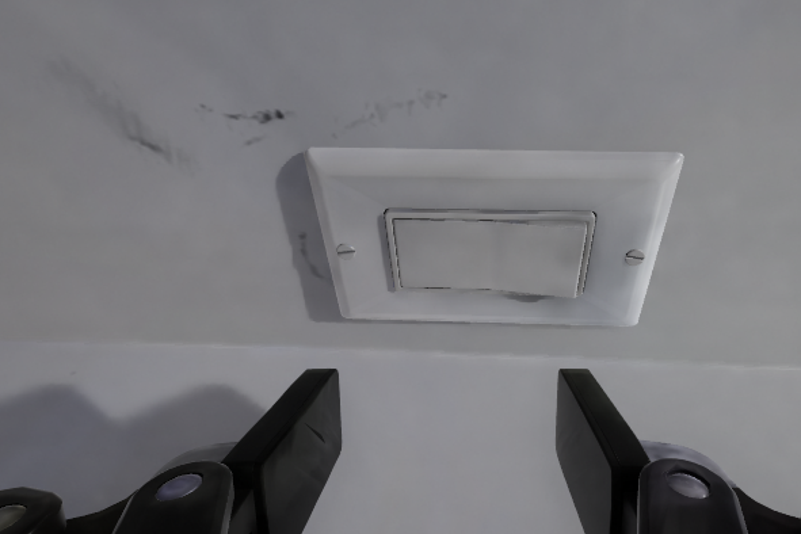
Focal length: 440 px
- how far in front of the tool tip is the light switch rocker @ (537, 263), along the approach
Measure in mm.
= 45
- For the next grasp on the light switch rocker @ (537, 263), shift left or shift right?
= right
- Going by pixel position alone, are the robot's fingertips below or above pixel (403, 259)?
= below
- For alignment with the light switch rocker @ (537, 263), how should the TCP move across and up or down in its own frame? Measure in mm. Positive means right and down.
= [+28, -26]
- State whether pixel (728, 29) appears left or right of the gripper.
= right
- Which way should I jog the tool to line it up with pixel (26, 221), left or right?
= left
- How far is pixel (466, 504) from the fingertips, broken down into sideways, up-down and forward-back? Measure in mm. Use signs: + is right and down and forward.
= [+4, +47, +23]
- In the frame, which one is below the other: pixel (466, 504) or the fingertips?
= pixel (466, 504)
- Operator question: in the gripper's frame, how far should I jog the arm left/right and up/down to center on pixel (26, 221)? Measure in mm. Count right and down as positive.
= [-159, -38]
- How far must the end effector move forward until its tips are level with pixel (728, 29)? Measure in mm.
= 21
